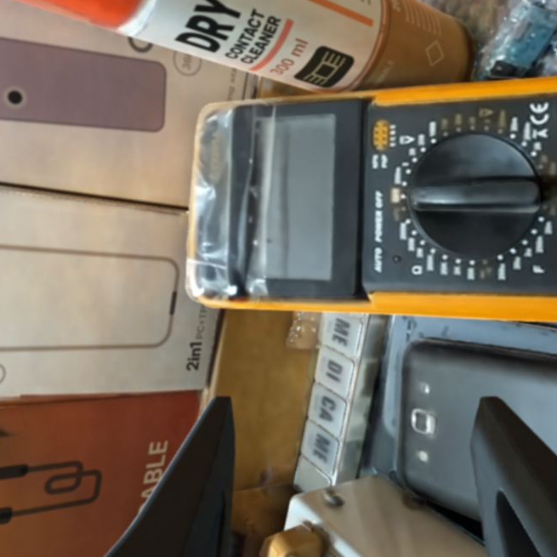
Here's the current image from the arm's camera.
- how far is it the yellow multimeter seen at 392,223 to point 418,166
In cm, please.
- 2.3cm
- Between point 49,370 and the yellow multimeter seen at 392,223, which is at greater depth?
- point 49,370
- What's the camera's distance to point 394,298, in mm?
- 217mm
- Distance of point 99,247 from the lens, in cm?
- 27.5cm
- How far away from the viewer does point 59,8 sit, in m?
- 0.191m
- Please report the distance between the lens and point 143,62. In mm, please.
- 267mm
